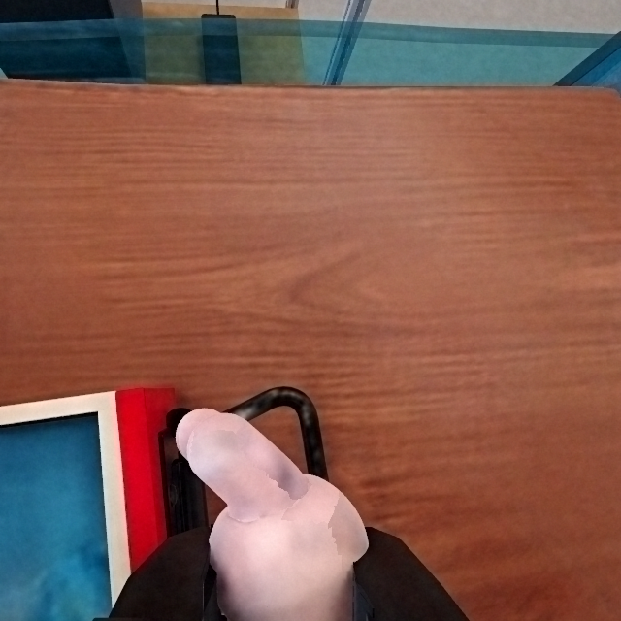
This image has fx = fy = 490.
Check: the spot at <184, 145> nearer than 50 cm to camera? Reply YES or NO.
YES

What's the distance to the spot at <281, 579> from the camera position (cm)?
about 8.7 cm

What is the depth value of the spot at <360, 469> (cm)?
about 24.5 cm

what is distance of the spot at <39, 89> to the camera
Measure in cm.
about 25.0 cm

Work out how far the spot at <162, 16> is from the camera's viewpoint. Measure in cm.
about 86.2 cm

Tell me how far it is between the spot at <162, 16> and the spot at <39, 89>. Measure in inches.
about 29.4 in

